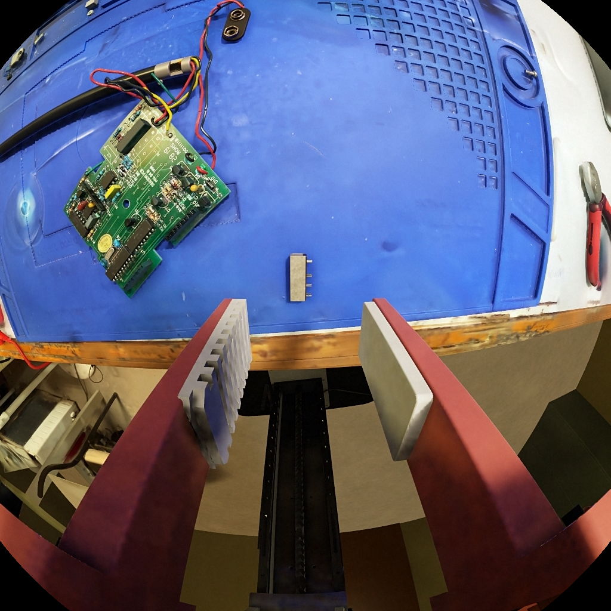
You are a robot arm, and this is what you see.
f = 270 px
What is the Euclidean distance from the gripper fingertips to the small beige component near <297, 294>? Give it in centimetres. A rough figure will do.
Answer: 5 centimetres.
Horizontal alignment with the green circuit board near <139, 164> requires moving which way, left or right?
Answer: Left.
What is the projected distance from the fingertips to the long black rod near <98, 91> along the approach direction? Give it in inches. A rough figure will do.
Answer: 2 inches.
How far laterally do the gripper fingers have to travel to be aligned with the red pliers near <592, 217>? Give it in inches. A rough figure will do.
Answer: Right by 9 inches.
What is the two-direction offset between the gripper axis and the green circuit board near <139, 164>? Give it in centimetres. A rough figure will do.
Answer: Left by 8 centimetres; up by 6 centimetres.
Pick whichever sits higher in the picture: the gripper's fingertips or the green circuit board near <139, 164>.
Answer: The green circuit board near <139, 164>.
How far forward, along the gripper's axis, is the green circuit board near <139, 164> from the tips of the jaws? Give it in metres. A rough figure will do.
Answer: 0.05 metres.
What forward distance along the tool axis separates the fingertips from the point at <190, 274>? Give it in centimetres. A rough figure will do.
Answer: 6 centimetres.
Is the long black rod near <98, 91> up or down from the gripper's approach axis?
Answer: Up.
